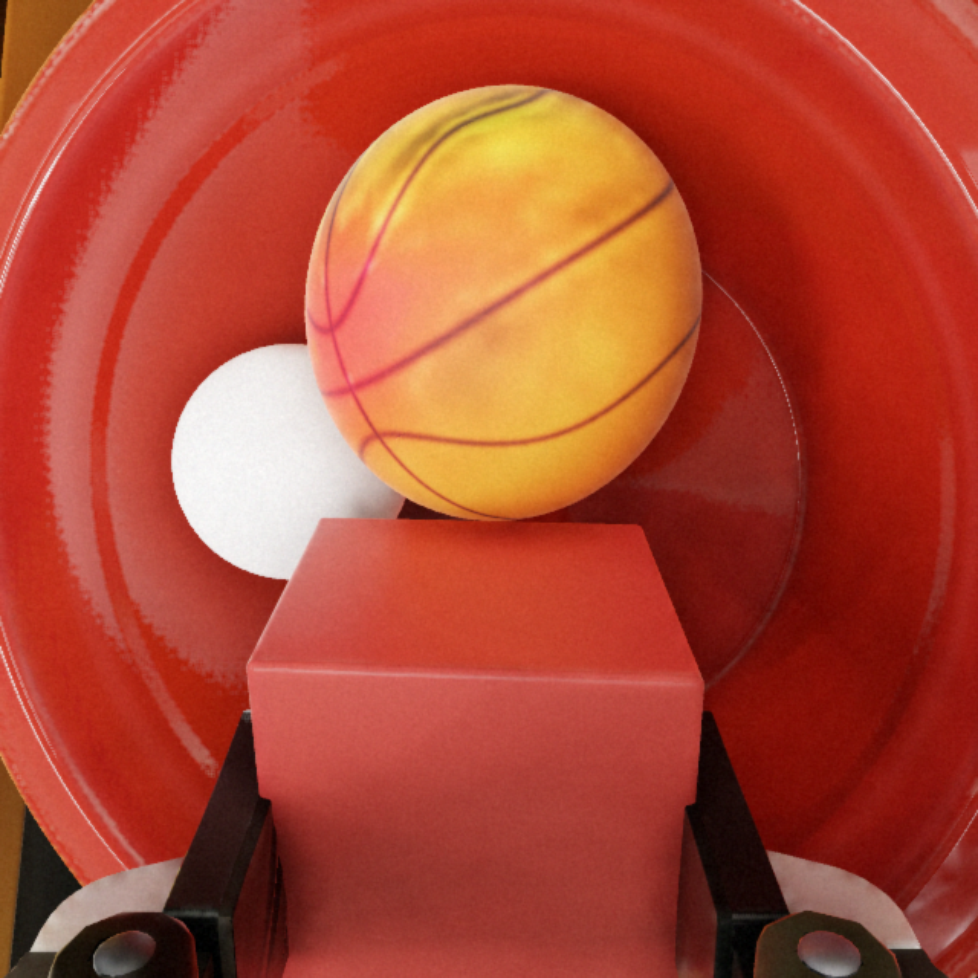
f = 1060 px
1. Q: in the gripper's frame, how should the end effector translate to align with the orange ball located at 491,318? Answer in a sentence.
I'd say 0.1 centimetres to the right and 5.7 centimetres up.
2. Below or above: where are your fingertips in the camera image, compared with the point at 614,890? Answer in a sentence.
The fingertips appear above the point at 614,890 in the camera image.
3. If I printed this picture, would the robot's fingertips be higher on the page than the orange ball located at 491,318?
No.
